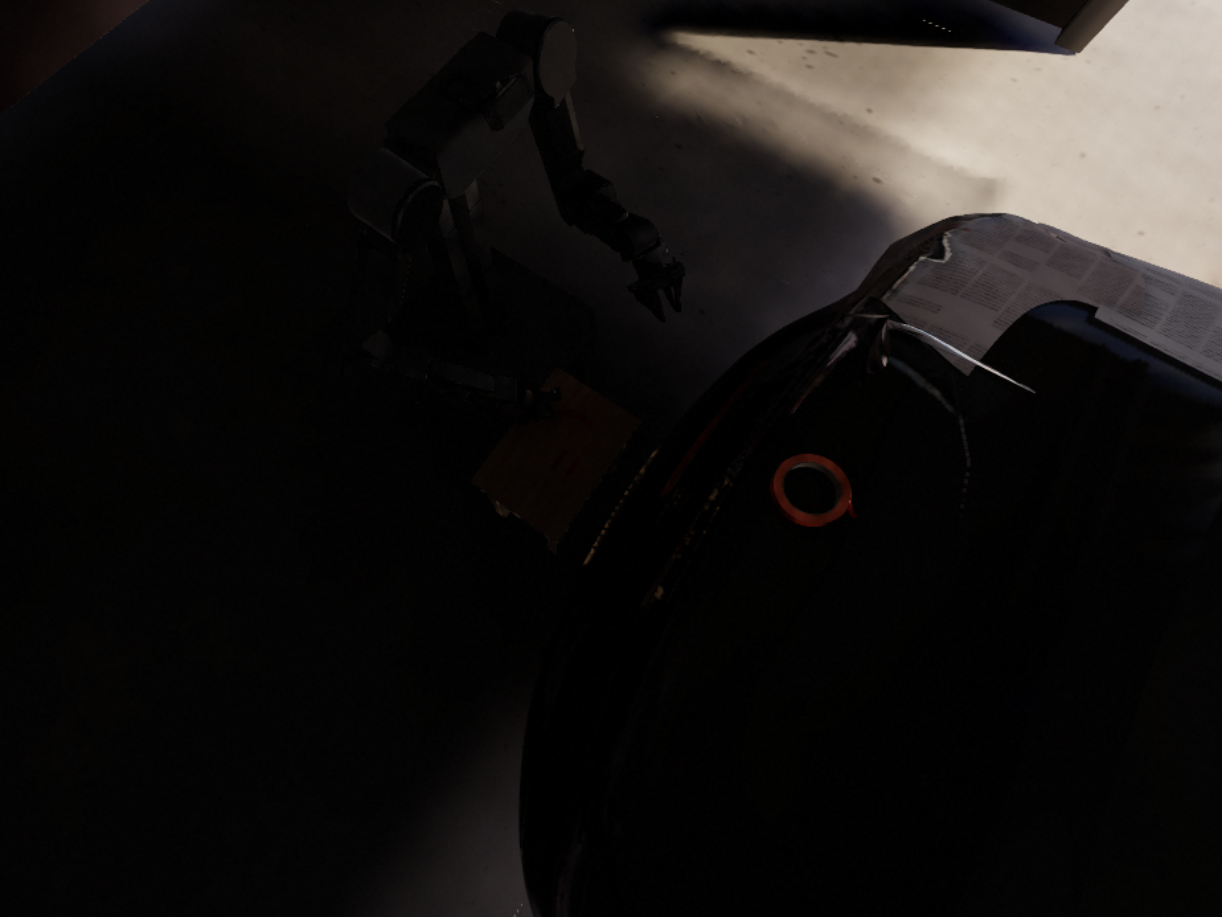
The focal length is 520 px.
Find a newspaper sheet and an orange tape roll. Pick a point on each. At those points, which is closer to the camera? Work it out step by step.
Newspaper sheet: pixel (981, 260), depth ≈ 83.3 cm
Orange tape roll: pixel (814, 459), depth ≈ 73.0 cm
Compare the depths: 73.0 < 83.3
Answer: orange tape roll
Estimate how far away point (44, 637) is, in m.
1.760
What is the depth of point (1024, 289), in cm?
81.5
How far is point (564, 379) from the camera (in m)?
1.455
